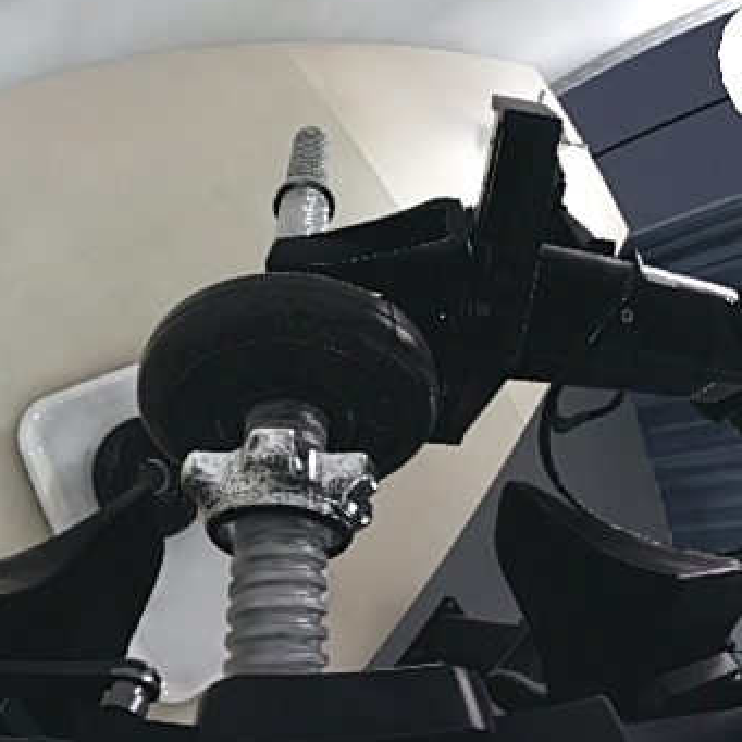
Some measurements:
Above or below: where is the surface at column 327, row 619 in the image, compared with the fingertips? below
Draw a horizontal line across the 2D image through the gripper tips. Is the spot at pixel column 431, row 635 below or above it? below
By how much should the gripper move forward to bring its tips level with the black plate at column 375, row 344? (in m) ~0.006 metres
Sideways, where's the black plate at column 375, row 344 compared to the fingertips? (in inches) 0.5 inches to the right
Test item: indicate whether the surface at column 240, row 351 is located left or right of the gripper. left
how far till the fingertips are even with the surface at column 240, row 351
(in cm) ~1.1 centimetres
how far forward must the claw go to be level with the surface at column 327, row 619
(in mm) ~234 millimetres
